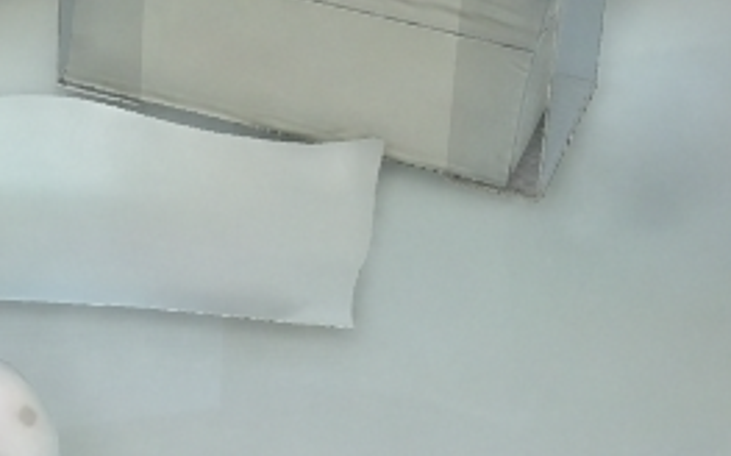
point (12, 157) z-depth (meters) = 2.35
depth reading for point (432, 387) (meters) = 2.23
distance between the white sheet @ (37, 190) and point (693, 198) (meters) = 0.35
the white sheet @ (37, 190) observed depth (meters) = 2.33
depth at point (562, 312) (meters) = 2.28
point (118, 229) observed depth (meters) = 2.31
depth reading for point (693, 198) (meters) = 2.36
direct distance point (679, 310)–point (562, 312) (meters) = 0.06
